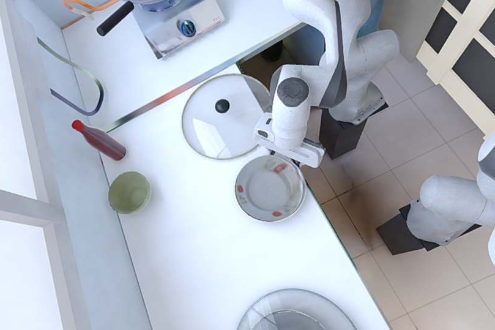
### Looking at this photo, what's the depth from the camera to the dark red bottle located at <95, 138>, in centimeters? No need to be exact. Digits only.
95

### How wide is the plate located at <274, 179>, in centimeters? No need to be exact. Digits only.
20

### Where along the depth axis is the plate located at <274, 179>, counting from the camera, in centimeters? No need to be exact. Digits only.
92

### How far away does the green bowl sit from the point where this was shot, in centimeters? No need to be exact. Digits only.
103

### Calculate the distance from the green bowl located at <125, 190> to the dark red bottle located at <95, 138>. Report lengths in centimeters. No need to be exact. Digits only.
19

